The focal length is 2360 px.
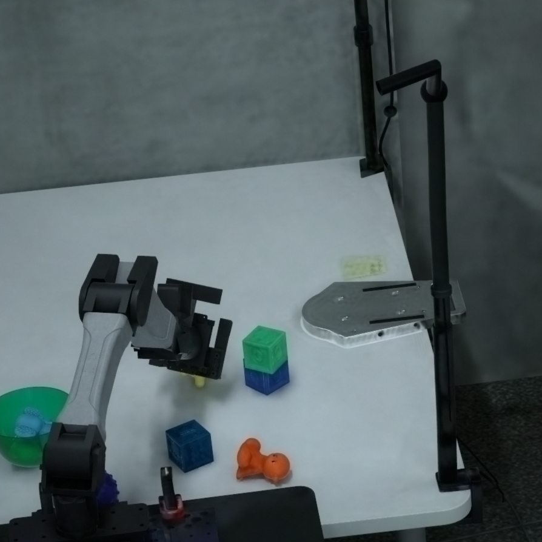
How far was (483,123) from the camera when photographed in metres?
4.774

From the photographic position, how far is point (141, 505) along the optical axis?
3.401 m

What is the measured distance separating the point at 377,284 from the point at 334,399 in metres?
0.346

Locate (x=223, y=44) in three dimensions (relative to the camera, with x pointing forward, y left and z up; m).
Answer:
(4.527, 0.091, 0.435)

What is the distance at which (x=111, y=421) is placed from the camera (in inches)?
153.40

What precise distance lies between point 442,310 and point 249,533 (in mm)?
438

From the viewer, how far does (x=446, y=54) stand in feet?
15.391

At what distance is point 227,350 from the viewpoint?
4.061 m

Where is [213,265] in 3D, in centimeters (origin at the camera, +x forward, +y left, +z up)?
(432.5, 10.5, 0.9)

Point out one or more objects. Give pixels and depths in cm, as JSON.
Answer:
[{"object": "yellow sticky note", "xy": [348, 265], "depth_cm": 427.9}, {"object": "dark blue cube", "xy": [196, 450], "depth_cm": 374.3}, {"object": "green cube", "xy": [259, 354], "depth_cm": 387.3}]

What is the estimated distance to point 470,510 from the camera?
145.19 inches

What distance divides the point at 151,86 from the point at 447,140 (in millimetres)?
638

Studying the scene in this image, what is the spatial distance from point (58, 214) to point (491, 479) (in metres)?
1.029

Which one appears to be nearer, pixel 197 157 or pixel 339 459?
pixel 339 459

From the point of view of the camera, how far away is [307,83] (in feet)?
15.026

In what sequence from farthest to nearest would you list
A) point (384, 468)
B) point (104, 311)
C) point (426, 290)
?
point (426, 290) → point (384, 468) → point (104, 311)

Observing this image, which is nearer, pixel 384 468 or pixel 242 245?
pixel 384 468

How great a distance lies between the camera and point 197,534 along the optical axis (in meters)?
3.401
